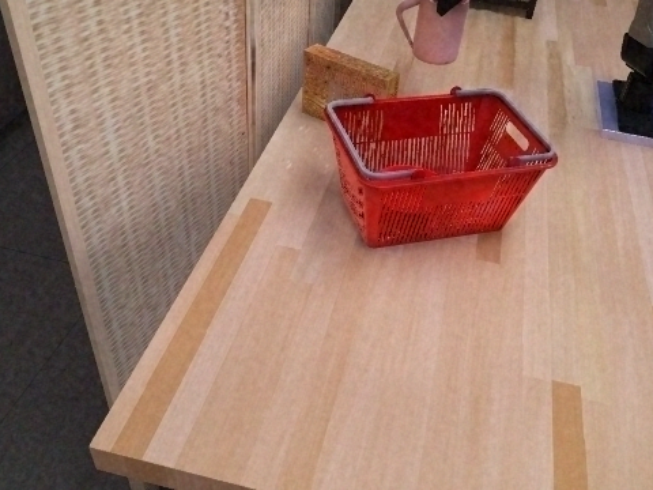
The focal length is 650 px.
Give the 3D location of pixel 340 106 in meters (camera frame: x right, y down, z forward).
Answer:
(0.021, -0.196, 0.928)

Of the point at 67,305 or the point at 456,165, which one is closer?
the point at 456,165

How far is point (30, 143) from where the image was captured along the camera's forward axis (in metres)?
2.406

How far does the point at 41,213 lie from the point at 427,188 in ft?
5.447

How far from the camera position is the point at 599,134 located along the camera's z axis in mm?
1183

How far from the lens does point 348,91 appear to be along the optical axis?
109.1 centimetres

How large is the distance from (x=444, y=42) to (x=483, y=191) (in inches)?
11.54

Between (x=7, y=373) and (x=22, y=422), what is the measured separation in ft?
0.529

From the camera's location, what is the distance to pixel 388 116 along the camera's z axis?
95.6 centimetres

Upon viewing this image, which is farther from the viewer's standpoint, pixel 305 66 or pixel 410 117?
pixel 305 66

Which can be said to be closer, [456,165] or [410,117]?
[410,117]

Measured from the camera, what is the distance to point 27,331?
5.770ft

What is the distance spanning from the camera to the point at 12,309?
1812mm

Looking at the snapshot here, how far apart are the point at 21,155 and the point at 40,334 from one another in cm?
87.0

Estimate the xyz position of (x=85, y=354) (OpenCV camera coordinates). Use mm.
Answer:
(-623, 283, 1712)

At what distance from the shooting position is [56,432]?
1541 millimetres

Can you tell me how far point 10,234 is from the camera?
2036mm
